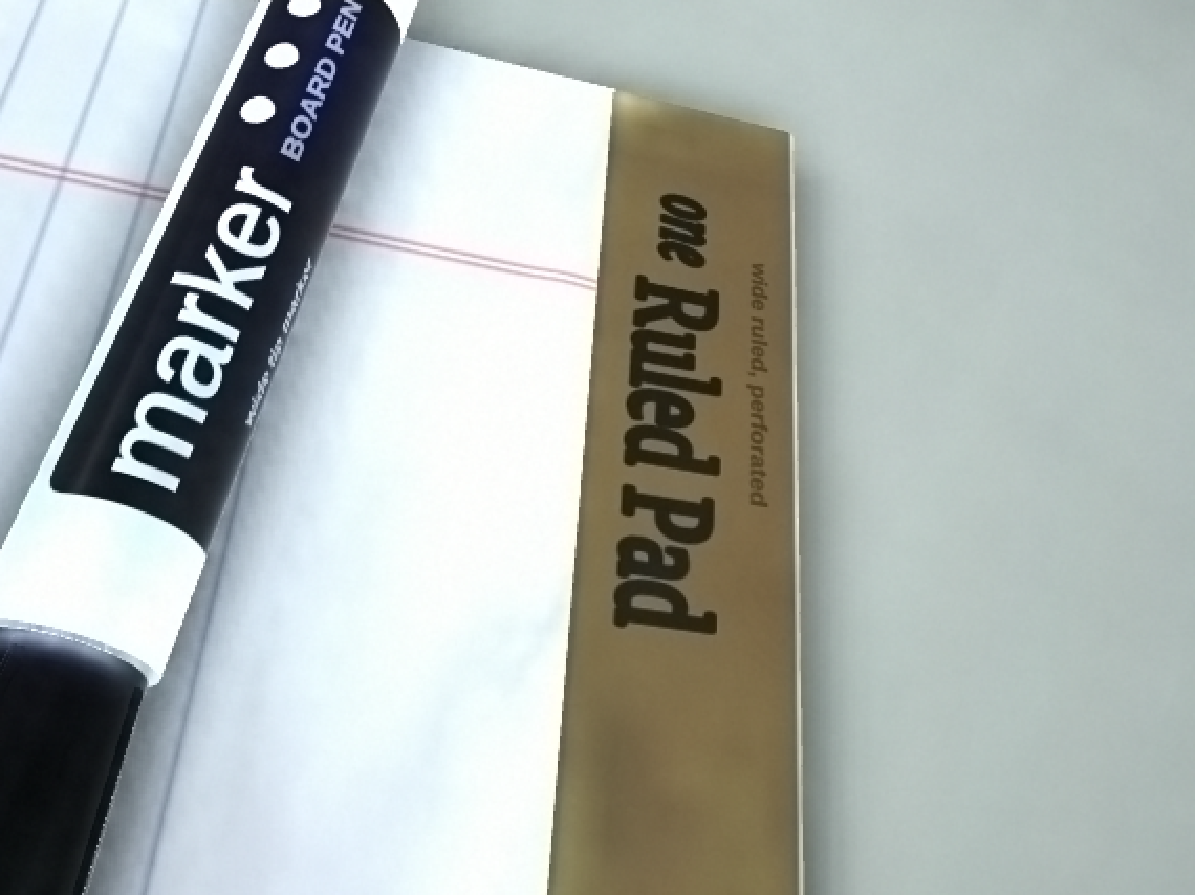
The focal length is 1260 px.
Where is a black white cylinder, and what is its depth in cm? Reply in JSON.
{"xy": [300, 53], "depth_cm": 13.7}
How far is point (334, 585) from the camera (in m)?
0.13
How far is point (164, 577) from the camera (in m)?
0.11
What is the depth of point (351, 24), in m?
0.14
